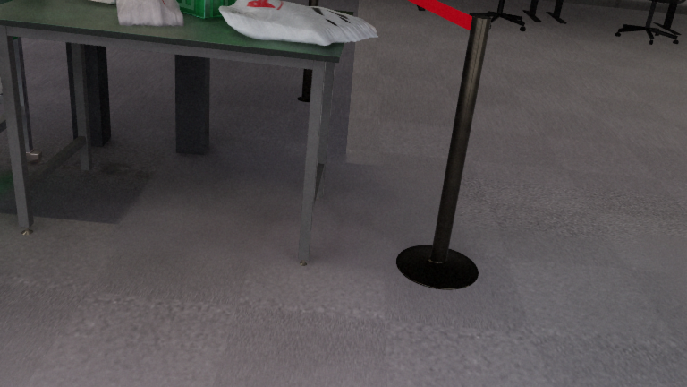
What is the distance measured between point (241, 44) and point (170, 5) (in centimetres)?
35.9

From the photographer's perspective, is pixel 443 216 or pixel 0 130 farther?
pixel 0 130

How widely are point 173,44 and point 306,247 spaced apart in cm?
85.6

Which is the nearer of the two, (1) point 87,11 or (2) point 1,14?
(2) point 1,14

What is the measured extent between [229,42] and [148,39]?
25.8 centimetres

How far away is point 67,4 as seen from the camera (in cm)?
242.7

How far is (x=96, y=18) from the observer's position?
226.3 cm

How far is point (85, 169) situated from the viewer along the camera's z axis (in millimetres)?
3016

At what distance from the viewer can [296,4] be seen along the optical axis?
93.53 inches

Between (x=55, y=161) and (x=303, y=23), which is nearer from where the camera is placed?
(x=303, y=23)

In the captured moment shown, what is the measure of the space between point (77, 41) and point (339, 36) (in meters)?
0.866

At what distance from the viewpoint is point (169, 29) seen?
2223 millimetres

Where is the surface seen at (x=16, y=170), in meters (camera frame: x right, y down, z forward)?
(-1.180, -0.082, 2.422)

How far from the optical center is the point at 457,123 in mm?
2331

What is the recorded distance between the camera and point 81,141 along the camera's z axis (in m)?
2.913

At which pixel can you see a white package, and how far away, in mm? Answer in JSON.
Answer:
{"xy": [300, 30], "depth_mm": 2199}

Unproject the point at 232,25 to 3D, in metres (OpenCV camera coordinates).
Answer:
(-0.361, -0.544, 2.175)

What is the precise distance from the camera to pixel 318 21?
2279mm
